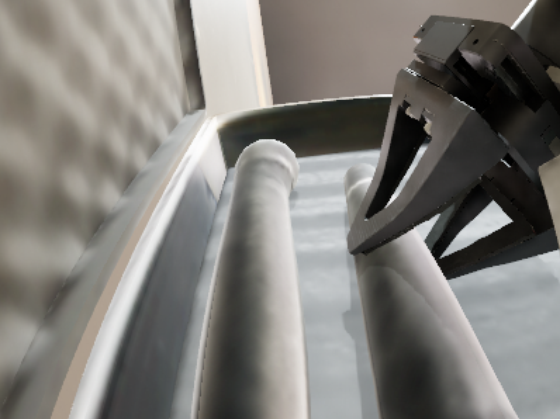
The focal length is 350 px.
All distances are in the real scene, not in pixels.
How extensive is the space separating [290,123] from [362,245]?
0.204 m

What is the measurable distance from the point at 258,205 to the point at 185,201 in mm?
52

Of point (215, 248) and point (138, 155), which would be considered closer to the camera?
point (138, 155)

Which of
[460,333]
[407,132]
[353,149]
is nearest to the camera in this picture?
[460,333]

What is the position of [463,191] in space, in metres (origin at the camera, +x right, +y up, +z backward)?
(0.061, 0.006, -0.105)

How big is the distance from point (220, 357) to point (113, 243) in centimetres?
6.7

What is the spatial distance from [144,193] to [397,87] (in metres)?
0.133

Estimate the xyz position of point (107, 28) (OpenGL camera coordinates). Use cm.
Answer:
(-9.1, 9.3, -14.9)

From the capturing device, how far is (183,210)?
20.2cm

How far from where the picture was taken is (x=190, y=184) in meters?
0.222

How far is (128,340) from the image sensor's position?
0.114 m

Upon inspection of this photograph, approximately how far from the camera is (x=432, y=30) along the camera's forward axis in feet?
0.368

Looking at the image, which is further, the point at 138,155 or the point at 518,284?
the point at 138,155

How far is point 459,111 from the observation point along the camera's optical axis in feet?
0.292

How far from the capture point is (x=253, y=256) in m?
0.146

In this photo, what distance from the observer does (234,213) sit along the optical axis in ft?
0.609

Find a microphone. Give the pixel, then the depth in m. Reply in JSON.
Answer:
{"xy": [230, 402], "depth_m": 0.091}

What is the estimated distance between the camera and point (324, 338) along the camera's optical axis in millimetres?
150
